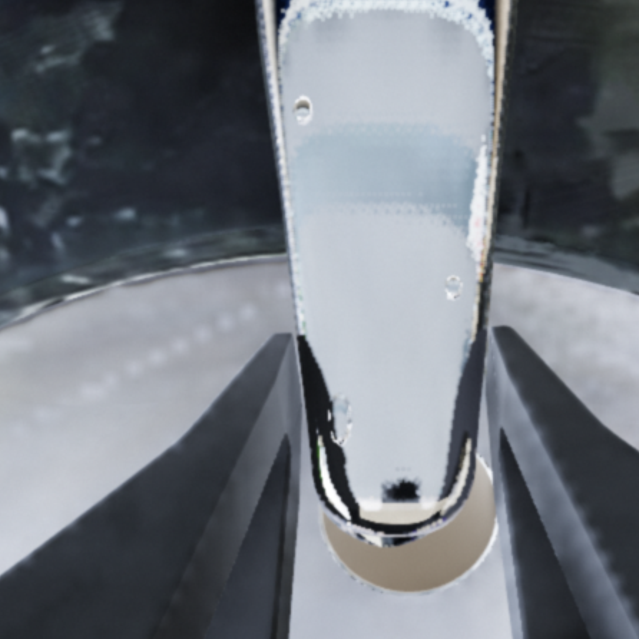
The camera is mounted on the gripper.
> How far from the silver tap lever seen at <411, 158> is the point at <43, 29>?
~20.2 cm
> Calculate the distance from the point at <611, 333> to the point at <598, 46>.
~12.5 cm
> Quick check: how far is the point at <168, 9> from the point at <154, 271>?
~9.2 cm
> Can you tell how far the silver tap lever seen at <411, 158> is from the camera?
~10.9 cm
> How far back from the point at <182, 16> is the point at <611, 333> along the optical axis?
~5.5 cm
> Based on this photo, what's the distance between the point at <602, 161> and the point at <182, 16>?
~15.1 cm
